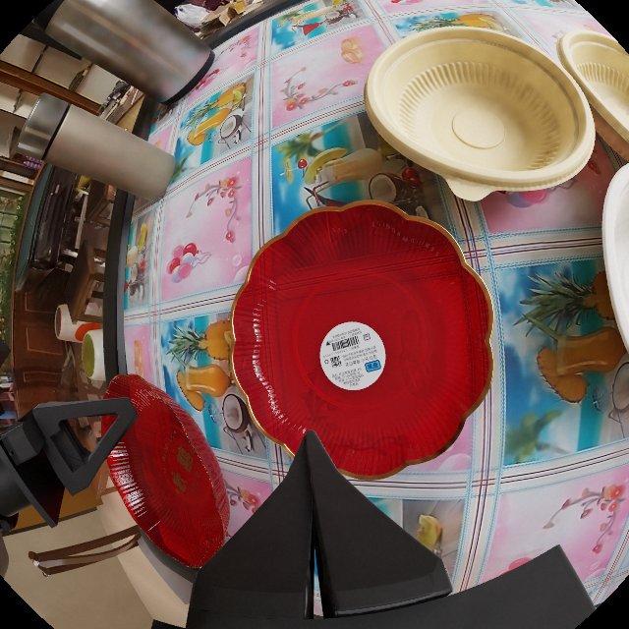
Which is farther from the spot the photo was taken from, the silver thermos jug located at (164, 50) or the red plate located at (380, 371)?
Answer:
The silver thermos jug.
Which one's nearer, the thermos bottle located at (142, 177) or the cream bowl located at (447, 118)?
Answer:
The cream bowl.
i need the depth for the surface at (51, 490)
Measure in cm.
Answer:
10.6 cm.
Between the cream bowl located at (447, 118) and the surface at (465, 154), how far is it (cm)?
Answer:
3.7 cm.
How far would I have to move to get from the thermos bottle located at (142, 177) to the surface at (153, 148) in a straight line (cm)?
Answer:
3.9 cm.
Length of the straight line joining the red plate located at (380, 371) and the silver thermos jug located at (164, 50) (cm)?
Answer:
46.9 cm.
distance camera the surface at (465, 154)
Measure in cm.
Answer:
15.3 cm.
